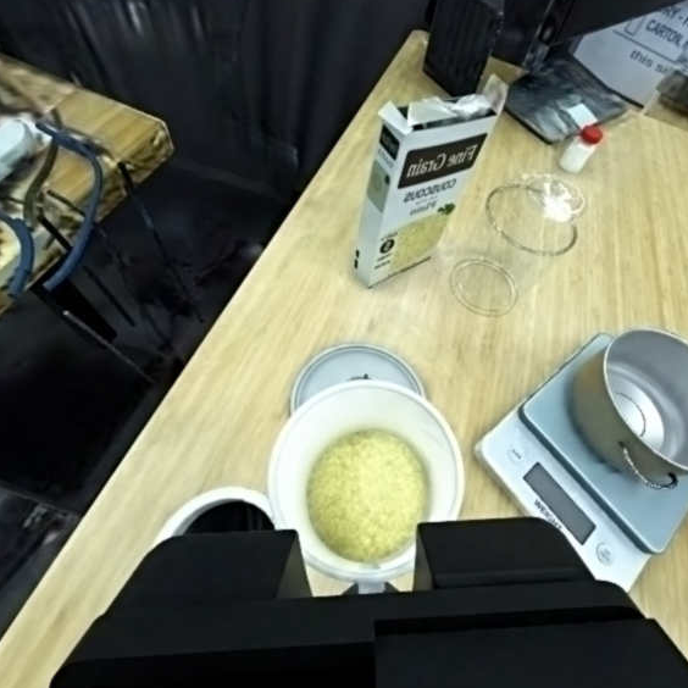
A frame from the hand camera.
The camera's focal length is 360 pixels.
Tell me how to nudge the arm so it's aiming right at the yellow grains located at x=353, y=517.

left 0.8 cm / up 0.6 cm

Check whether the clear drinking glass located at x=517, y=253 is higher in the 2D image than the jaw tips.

yes

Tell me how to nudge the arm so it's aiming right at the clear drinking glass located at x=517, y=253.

right 12.9 cm / up 12.7 cm

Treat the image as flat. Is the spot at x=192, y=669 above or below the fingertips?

below

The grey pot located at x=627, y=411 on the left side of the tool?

no

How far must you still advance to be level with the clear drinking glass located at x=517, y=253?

20.1 cm

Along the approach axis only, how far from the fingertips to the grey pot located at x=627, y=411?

18.1 cm

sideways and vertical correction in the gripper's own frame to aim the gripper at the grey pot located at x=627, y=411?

right 23.8 cm / down 1.2 cm

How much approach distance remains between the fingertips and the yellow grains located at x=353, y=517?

3.5 cm

